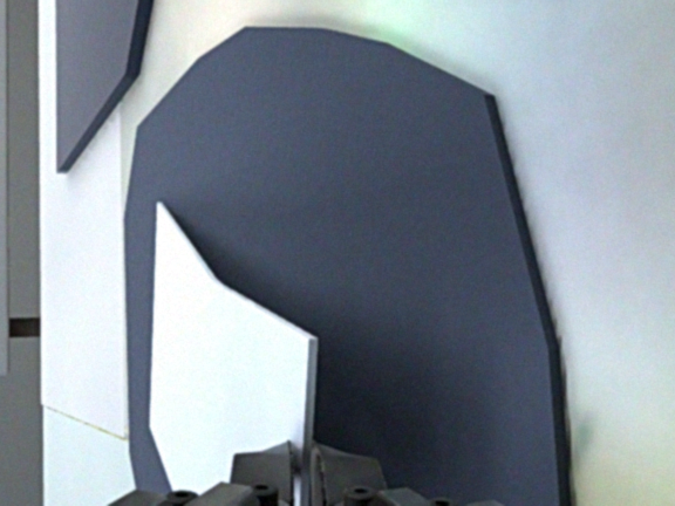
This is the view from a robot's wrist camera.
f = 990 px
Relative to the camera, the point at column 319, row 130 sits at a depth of 12.8 inches.
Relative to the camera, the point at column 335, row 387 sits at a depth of 12.2 inches.
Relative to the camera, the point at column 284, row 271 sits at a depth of 13.9 inches.
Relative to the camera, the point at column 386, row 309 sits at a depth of 11.0 inches.
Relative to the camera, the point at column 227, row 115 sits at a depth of 16.4 inches.
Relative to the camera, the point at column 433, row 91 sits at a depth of 10.0 inches.
